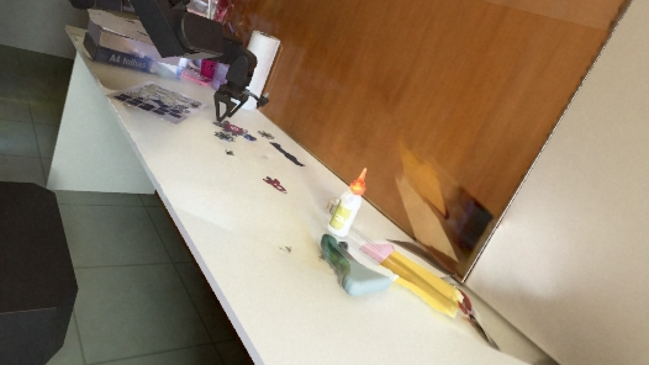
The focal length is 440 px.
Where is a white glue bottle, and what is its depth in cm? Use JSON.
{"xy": [347, 204], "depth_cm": 89.2}
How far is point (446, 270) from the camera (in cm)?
93.0
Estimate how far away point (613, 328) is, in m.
0.715
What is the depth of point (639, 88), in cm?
72.2
